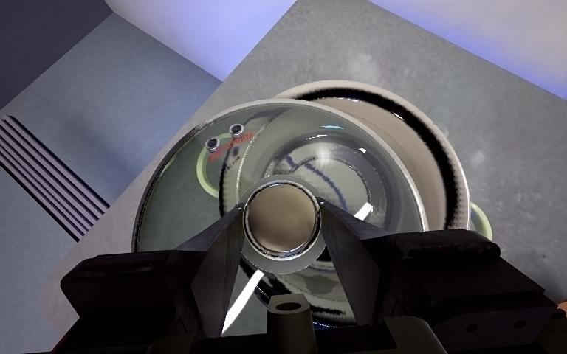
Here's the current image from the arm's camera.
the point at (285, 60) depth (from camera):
40.0 centimetres
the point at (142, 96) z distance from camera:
125.0 centimetres
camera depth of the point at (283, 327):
3.9 centimetres
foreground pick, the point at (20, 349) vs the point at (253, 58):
The point at (253, 58)
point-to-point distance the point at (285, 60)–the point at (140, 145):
113.5 centimetres
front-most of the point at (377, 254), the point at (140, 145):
The point at (377, 254)
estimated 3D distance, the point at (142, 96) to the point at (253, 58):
119.8 centimetres
